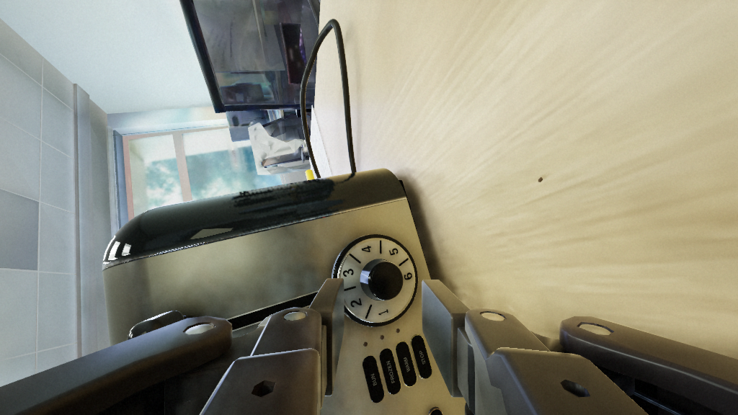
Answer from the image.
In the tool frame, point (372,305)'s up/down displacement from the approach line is 14mm down.
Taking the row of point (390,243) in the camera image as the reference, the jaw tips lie below it.
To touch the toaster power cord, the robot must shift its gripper 35mm left, 199mm up and 109mm forward.
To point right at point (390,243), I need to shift 7mm right and 18mm up.
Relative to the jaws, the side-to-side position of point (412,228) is 22mm right.
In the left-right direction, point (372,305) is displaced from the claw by 4mm left.
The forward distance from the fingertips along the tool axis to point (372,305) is 35mm.
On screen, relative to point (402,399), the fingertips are higher.
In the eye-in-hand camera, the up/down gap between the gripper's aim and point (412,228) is 27mm up.
